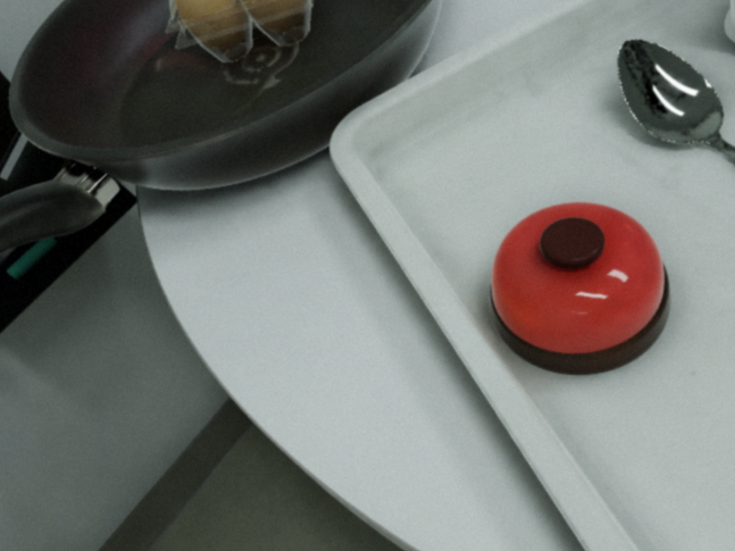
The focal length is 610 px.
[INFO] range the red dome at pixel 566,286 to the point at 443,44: 24.2 cm.
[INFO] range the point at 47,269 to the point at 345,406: 50.5 cm.
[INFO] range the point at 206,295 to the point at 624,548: 23.4 cm.
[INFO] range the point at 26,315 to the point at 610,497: 72.4 cm.
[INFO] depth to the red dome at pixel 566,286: 21.8 cm.
